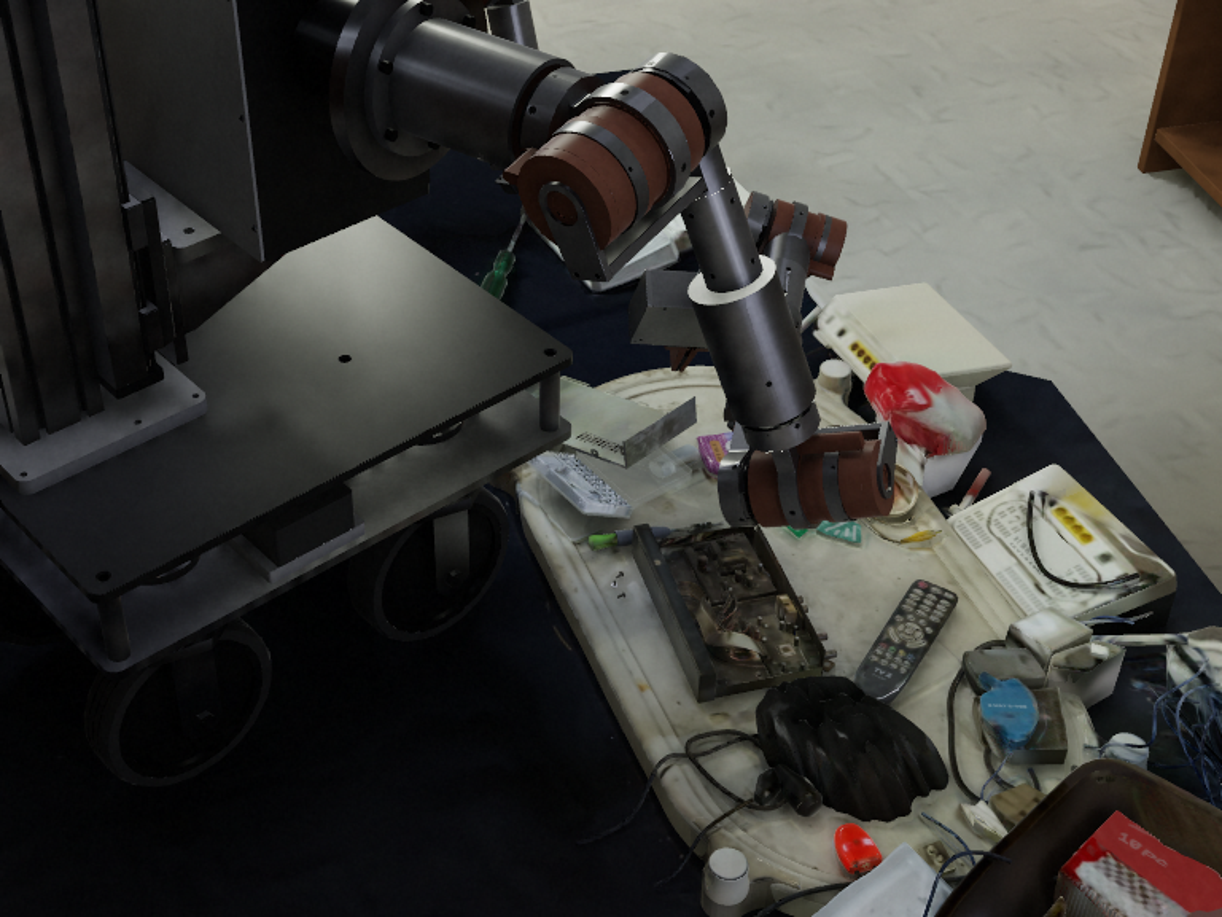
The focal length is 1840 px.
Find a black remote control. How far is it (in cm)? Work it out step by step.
Pixel: (882, 678)
Edge pixels: (884, 627), (927, 654)
Apparent size = sqrt((927 - 884)^2 + (654 - 627)^2) = 51 px
True size ≈ 5.5 cm
Depth = focal length * true size / apparent size = 1840 * 5.5 / 51 = 198.4 cm
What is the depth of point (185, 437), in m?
1.653
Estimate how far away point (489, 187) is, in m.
2.744
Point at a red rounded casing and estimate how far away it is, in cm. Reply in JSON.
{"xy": [856, 844], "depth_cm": 175.0}
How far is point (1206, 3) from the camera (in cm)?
265.7
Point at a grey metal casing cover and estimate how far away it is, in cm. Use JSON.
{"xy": [634, 424], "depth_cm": 221.0}
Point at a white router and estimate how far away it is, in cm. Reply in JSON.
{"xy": [1093, 542], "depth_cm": 205.8}
